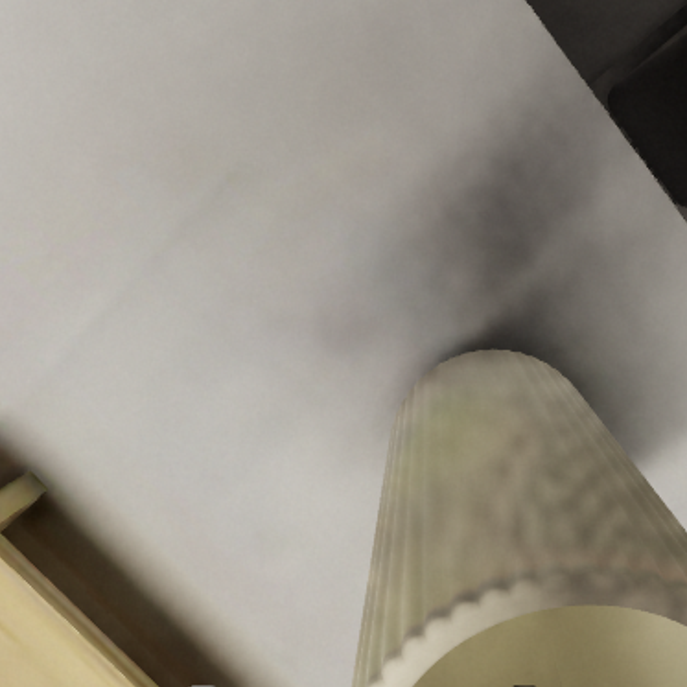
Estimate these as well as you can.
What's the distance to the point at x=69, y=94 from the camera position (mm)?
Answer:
About 324mm.
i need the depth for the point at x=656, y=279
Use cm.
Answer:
About 31.0cm.
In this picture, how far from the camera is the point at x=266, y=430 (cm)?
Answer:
About 33.4cm.
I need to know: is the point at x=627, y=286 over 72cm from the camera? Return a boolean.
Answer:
False
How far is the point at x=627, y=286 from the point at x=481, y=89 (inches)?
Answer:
About 3.4in.
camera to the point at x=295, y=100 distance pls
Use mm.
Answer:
About 316mm.
